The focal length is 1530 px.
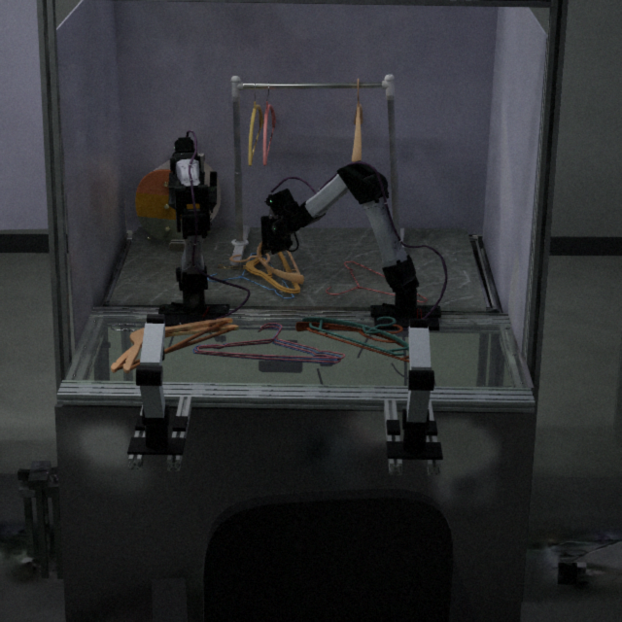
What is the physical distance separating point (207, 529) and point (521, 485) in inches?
33.03

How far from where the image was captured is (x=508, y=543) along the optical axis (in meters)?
4.088

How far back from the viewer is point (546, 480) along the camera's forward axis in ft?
16.660

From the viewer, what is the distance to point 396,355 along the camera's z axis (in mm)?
4091

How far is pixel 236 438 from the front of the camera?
13.045 ft

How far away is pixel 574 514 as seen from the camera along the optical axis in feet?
15.976

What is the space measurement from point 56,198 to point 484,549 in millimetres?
1463

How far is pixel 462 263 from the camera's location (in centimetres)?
480.9

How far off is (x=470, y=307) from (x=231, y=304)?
2.294 feet

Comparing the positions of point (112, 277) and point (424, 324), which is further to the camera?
point (112, 277)

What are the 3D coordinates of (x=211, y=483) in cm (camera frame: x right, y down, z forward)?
(-26.2, 45.3, 402.5)

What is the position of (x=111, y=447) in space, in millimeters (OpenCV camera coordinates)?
(-520, 356, 3987)

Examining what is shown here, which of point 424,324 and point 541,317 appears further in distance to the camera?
point 541,317

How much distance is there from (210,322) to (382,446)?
641 mm

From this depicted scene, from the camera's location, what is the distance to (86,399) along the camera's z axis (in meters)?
3.909

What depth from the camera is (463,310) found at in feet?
14.680

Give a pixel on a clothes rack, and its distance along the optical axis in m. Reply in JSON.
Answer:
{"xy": [236, 86], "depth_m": 4.722}

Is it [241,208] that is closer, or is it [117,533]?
[117,533]
